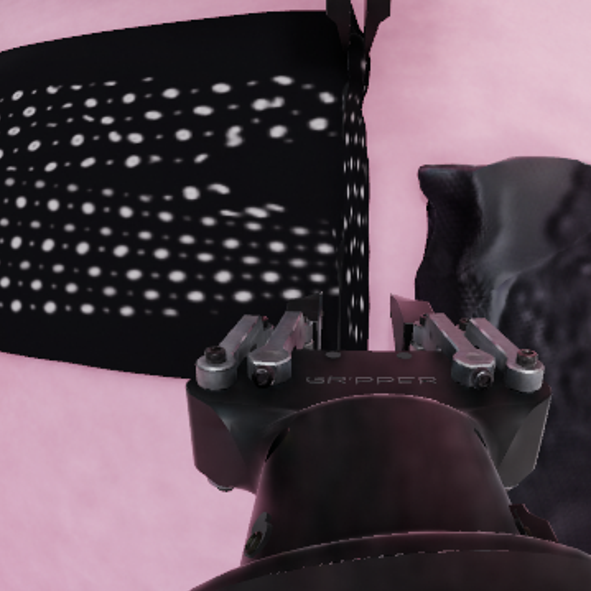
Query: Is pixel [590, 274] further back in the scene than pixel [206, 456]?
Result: Yes.
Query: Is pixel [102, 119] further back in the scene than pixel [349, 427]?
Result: Yes.
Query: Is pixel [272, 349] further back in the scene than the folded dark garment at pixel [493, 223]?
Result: No.
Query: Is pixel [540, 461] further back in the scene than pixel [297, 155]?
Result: No.
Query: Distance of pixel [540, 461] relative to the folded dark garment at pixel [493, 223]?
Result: Approximately 11.5cm.
